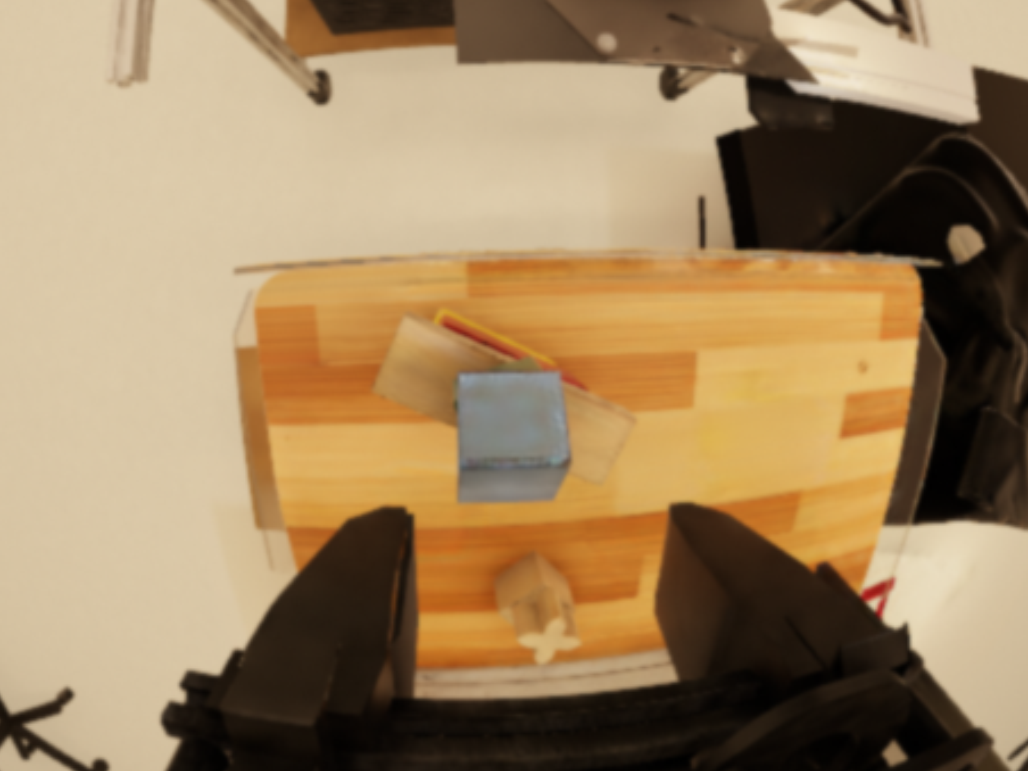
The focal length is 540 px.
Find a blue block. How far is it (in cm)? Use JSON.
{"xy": [524, 440], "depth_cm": 13.5}
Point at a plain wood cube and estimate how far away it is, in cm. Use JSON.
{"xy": [517, 585], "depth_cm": 25.8}
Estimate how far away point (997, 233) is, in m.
0.26
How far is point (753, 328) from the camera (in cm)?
25.3
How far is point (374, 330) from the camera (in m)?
0.25
